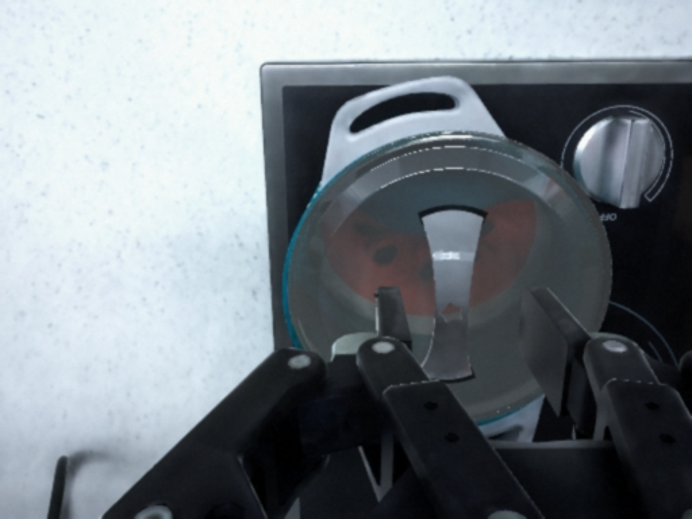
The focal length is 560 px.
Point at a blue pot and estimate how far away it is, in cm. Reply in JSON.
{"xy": [341, 135], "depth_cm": 18.3}
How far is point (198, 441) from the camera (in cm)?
9.4
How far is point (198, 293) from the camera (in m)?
0.29
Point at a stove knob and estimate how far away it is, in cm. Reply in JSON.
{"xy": [608, 154], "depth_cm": 25.7}
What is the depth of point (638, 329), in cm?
29.2
